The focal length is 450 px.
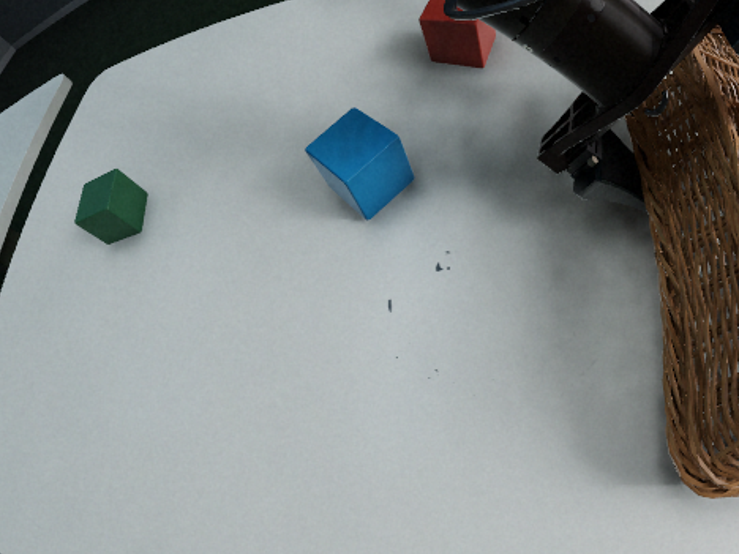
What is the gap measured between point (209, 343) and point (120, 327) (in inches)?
4.11

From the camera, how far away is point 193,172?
40.5cm

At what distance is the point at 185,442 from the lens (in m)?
0.293

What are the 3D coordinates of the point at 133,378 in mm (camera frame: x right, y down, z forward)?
(-193, 84, 329)

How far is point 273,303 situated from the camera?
1.049 ft

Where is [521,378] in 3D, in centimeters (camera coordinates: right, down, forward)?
(9.1, 5.8, 25.3)

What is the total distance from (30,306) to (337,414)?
15.48 inches

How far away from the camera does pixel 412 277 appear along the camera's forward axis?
0.979ft

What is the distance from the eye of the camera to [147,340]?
1.116 ft

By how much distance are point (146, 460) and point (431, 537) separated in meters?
0.219

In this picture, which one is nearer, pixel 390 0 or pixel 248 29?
pixel 390 0

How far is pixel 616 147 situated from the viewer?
0.789 ft

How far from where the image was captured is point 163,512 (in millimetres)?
274

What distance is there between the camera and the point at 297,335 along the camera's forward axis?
0.305 m

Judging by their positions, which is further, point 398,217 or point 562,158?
point 398,217

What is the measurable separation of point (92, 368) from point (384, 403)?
10.61 inches
